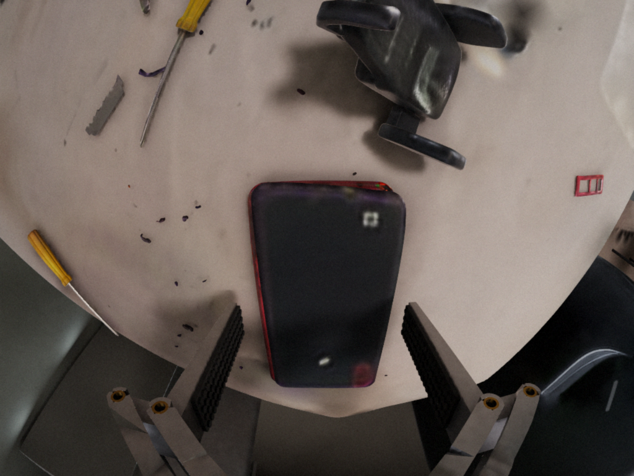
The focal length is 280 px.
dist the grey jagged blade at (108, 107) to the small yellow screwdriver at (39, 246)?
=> Approx. 0.142 m.
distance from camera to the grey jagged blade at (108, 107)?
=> Approx. 0.127 m.
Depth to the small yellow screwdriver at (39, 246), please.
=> Approx. 0.158 m.
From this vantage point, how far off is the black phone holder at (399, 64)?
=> Approx. 0.086 m.
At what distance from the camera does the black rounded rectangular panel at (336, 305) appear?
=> Approx. 0.172 m.
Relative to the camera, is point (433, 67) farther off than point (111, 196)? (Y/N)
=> N.
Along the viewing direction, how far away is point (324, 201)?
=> Approx. 0.144 m.
